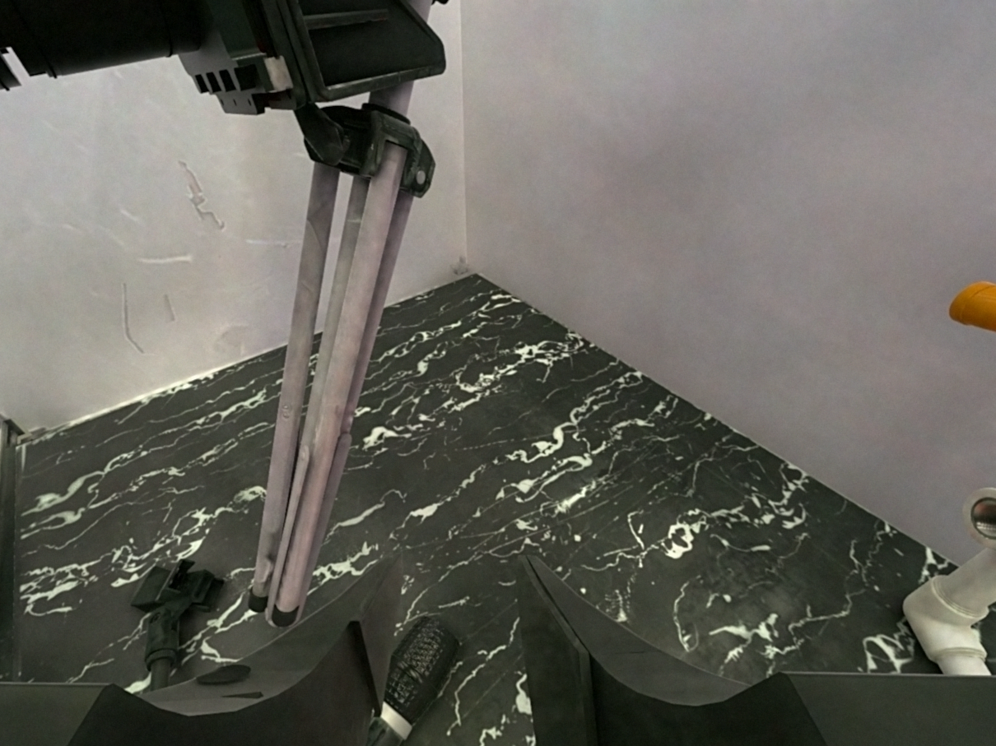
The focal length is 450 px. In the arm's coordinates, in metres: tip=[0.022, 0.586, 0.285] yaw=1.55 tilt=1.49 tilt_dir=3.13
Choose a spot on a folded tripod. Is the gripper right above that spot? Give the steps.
Folded tripod: at (346, 134)
Spot straight below the gripper: (475, 743)
Offset right in the picture ≈ -0.052 m
Offset up in the picture ≈ 0.163 m
Picture right, in the arm's axes = (cos(yaw), sin(yaw)) = (cos(1.55), sin(1.55)) = (0.021, 1.000)
Picture up, in the arm's axes = (-sin(yaw), cos(yaw)) = (-1.000, 0.021)
Move = offset right × picture right + offset up × picture up = -0.052 × (0.021, 1.000) + 0.163 × (-1.000, 0.021) = (-0.164, -0.049) m
New position = tip + move = (0.022, 0.586) + (-0.164, -0.049) = (-0.142, 0.537) m
Length of the move = √((-0.164)² + (-0.049)²) = 0.171 m
Lined up (within 0.02 m)? 0.171 ≥ 0.02, so no
